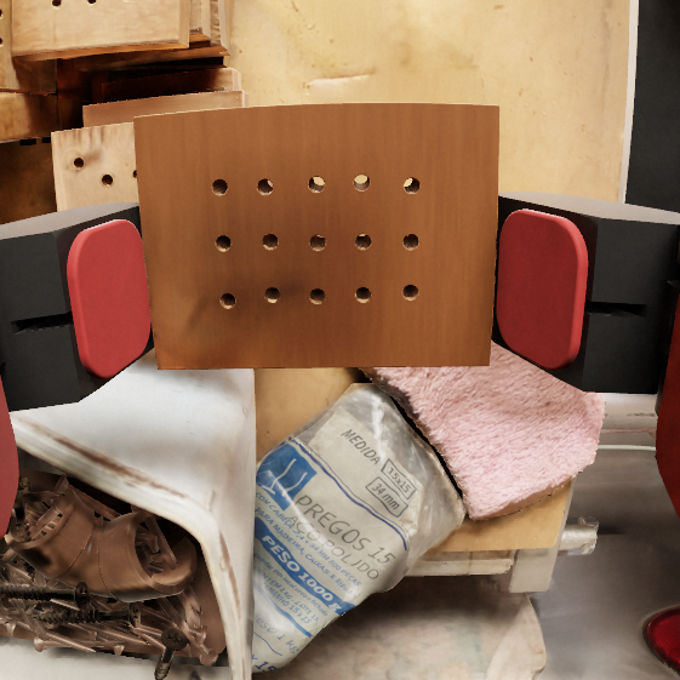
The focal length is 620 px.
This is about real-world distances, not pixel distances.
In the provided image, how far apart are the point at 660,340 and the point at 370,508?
247 millimetres

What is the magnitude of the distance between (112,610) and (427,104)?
0.222 meters

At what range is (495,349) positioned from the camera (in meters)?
0.344

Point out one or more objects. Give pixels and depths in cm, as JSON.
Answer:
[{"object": "brown pipe fitting", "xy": [73, 536], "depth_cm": 20.4}]

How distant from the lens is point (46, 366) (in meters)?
0.124

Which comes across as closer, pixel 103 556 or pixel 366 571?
pixel 103 556

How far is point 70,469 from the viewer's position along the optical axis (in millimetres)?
179

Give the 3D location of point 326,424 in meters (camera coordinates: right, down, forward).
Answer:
(-0.008, 0.049, 0.360)

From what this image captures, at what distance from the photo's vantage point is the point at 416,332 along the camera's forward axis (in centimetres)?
15.6

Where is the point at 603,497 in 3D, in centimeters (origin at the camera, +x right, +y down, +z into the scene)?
(34.2, 20.1, 74.2)

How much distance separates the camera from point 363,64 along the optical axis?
1.016 feet

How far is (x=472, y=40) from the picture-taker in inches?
12.02

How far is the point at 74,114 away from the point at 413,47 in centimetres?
17.6

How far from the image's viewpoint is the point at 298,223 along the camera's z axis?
5.80 inches

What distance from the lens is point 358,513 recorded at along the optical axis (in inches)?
13.50

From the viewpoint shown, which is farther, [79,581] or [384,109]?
[79,581]

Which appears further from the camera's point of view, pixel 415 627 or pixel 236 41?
pixel 415 627

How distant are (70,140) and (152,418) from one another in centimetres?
11.2
